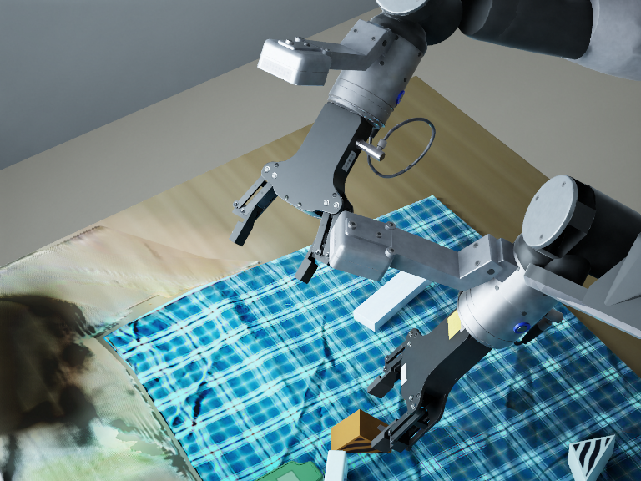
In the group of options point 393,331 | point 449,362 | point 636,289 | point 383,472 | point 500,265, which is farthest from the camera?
point 393,331

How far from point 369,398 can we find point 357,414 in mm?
48

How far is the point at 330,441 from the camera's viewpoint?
1105 mm

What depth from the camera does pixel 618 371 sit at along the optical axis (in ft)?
3.74

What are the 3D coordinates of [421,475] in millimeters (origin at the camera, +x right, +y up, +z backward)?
(87, -204, -1071)

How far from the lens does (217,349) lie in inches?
47.10

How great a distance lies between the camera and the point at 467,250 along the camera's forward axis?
0.95 m

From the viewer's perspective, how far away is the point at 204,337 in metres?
1.21

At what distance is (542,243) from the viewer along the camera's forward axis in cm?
89.0

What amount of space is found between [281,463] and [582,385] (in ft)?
0.93

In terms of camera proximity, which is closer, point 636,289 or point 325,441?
point 636,289

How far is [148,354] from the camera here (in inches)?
47.13

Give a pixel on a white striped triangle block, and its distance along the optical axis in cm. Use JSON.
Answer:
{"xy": [593, 464], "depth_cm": 103.4}

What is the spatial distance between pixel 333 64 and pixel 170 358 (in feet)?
1.16

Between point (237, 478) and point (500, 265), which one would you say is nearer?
point (500, 265)

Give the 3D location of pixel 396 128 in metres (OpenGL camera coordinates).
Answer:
(0.066, 0.098, -1.082)

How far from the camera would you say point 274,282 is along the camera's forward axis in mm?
1258

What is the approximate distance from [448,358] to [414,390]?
45 mm
